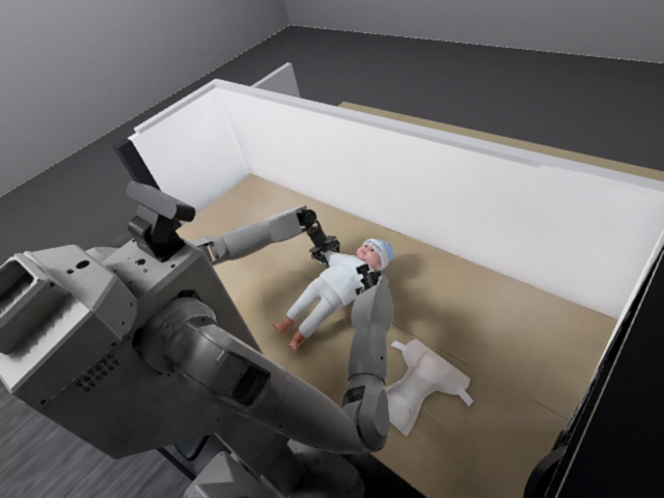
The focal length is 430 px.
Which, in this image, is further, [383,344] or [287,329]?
[287,329]

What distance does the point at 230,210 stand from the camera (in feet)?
7.252

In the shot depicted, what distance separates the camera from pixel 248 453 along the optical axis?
1265 mm

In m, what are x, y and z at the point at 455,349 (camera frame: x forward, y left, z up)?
(1.442, -0.416, -0.336)

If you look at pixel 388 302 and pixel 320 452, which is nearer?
pixel 388 302

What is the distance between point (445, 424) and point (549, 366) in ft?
1.244

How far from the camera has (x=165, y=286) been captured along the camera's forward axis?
82.1 cm

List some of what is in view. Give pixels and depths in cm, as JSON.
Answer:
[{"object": "baby doll", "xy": [332, 295], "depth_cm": 150.4}, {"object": "white diaper", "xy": [420, 377], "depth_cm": 139.0}]

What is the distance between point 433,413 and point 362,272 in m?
0.488

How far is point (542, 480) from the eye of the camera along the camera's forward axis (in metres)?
0.927

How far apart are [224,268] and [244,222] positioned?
297 mm

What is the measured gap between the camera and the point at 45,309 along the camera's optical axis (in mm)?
690

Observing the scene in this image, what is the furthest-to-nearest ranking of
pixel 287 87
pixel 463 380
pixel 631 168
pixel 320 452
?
pixel 287 87
pixel 631 168
pixel 320 452
pixel 463 380

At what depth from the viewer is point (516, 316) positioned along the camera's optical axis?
148.3 cm

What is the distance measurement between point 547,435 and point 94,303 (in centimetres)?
119.6

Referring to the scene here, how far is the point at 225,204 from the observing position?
2250mm

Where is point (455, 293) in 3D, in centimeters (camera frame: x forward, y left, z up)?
(159.8, -46.1, -16.4)

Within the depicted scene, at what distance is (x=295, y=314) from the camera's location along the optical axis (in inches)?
61.72
